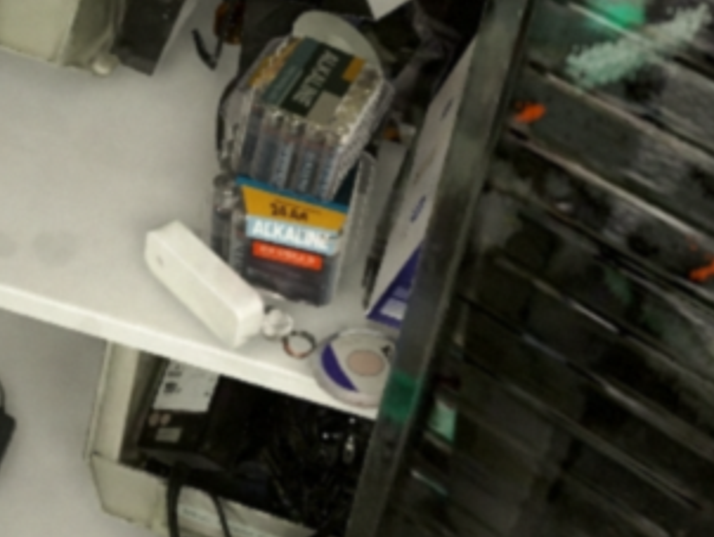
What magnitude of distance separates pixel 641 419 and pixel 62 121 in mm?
378

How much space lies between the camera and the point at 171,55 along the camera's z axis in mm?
786

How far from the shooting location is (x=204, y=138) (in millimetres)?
739

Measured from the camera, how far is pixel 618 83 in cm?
42.3

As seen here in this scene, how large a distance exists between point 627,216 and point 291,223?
0.705ft

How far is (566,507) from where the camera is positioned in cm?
54.5

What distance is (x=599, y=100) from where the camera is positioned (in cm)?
43.0

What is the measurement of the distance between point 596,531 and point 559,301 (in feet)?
0.356

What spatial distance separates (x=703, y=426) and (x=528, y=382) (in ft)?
0.230

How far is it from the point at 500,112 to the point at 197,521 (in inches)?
19.33

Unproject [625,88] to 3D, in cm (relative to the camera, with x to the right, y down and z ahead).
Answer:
(8.5, -5.7, 42.2)

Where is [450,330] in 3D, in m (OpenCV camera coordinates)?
(0.036, 0.024, 0.530)

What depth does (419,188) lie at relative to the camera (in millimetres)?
617

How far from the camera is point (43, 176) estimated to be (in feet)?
2.288

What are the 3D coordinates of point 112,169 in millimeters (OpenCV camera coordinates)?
(-129, -53, 710)

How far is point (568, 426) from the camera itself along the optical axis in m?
0.520

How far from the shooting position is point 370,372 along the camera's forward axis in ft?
2.046
